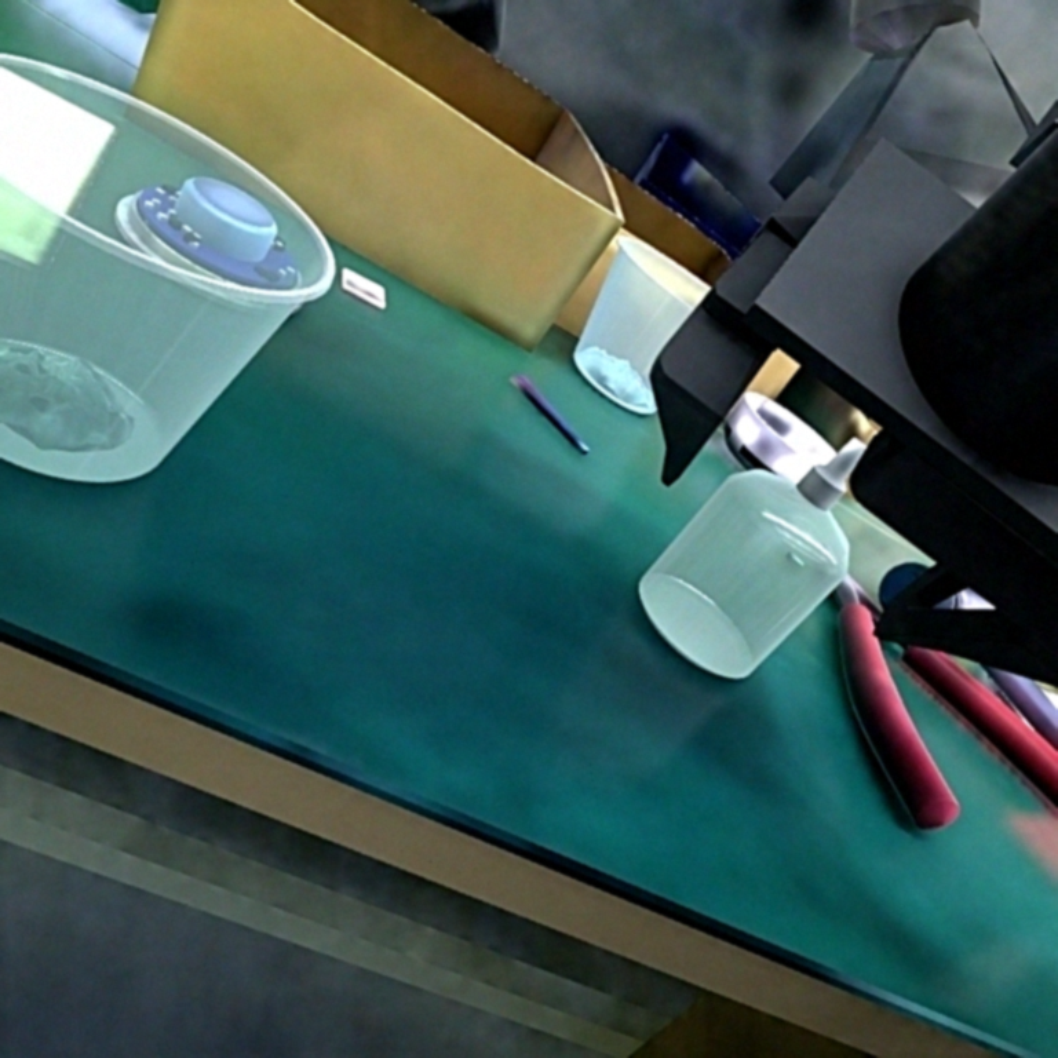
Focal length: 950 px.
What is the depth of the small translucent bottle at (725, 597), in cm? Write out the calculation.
Real size: about 5.8 cm
Edge pixels: (679, 652), (808, 501)
Size in pixels = sqrt((808 - 679)^2 + (652 - 501)^2) = 199 px
Distance from the camera = focal length * real size / size in pixels = 950 * 5.8 / 199 = 27.7 cm
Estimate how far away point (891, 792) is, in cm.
30.3
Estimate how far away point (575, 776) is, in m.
0.218
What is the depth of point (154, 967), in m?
0.958
